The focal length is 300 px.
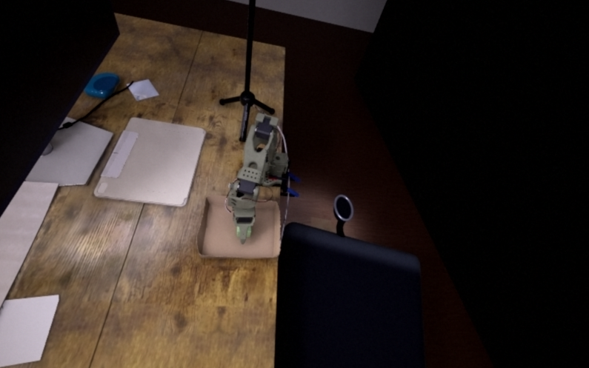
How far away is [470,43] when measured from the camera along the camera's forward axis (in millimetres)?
1300

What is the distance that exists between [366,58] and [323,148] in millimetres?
824

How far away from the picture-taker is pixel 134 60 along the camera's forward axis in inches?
42.35

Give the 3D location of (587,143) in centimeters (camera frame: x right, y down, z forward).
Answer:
(93.4, -13.0, 91.1)

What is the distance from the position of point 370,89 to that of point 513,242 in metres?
1.362

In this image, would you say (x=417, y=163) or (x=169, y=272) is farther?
(x=417, y=163)

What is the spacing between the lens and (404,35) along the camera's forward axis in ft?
5.660

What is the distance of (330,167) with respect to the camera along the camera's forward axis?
1.771 m

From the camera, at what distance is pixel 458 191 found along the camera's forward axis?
141.4cm

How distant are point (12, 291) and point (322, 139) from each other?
156.1 cm

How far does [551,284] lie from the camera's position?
1036 millimetres

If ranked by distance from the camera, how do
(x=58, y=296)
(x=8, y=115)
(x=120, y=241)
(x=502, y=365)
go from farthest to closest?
(x=502, y=365) > (x=120, y=241) > (x=58, y=296) > (x=8, y=115)

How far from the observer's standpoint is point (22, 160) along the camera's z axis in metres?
0.577

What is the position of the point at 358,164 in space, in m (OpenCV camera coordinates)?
(0.400, -0.124, 1.832)

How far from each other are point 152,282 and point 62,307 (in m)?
0.163

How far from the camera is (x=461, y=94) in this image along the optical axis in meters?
1.367
